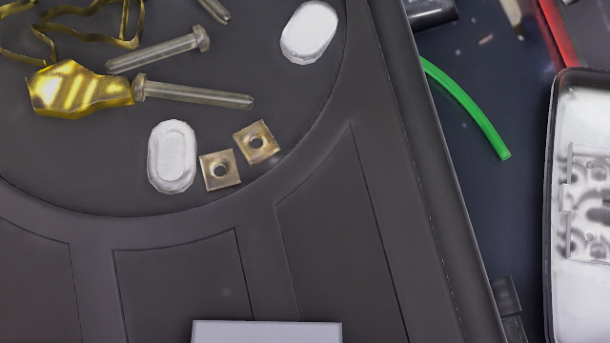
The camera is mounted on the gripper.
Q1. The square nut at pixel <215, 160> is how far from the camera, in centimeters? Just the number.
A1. 13

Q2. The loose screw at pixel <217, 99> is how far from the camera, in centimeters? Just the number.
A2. 14

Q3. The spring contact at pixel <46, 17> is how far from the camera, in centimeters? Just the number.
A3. 14

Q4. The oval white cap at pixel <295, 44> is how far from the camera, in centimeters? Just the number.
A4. 14

